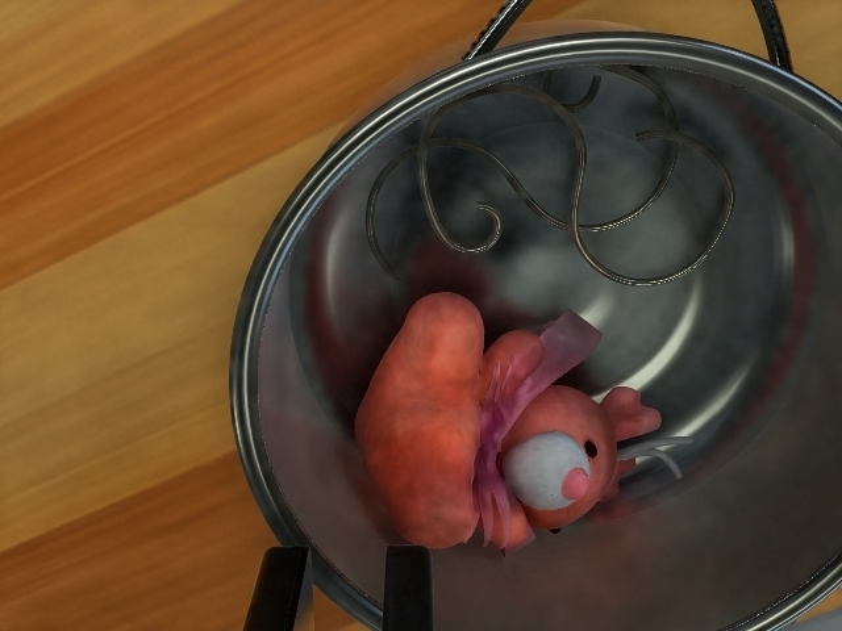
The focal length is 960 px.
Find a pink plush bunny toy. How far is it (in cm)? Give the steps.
Position in the image: (453, 439)
Edge pixels: (452, 293), (561, 527)
Size in the image = sqrt((561 - 452)^2 + (527 - 293)^2) = 258 px
Actual size: about 5.6 cm
Depth = focal length * actual size / size in the image = 960 * 5.6 / 258 = 20.8 cm
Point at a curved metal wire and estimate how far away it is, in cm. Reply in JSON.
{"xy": [457, 246], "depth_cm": 20.8}
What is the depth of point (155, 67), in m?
0.201
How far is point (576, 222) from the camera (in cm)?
20.4
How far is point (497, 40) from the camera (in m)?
0.149
